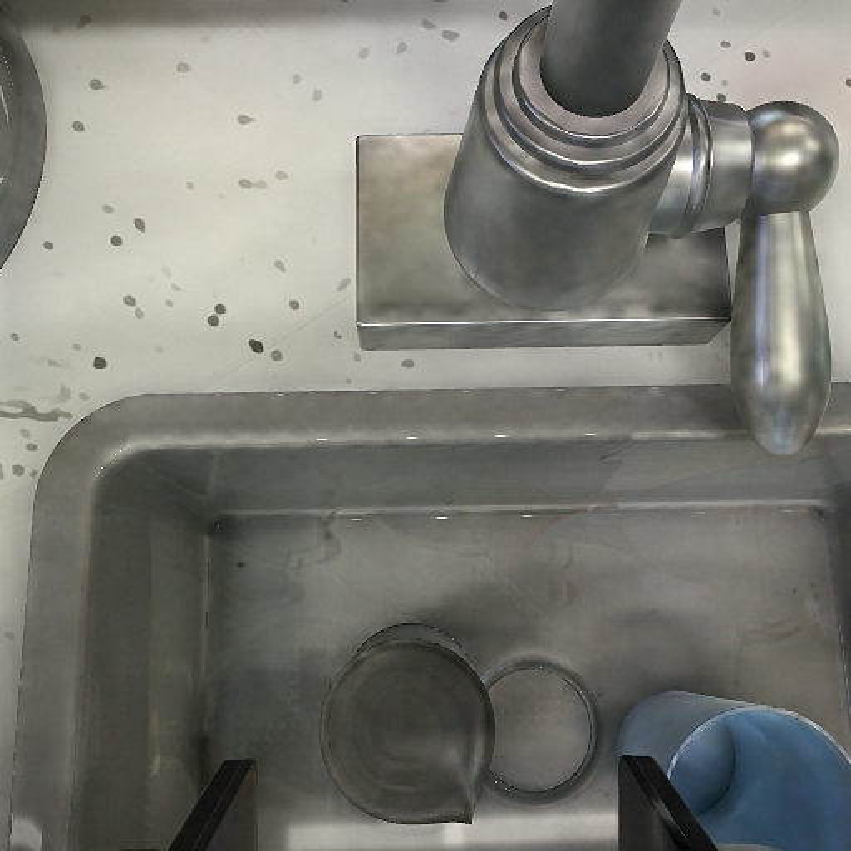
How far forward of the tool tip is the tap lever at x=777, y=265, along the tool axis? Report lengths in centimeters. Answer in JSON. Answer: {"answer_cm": 1.1}
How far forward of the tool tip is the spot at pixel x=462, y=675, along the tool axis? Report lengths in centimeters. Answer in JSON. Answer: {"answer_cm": 4.2}
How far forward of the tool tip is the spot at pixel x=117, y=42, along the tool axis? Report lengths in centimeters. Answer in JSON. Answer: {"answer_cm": 6.5}
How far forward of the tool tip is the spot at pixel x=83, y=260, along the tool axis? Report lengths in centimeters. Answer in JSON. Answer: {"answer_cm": 5.4}
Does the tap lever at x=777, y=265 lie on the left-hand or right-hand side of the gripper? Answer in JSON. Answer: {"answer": "right"}
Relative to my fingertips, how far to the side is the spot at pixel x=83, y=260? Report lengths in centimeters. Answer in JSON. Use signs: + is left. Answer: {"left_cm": 9.2}
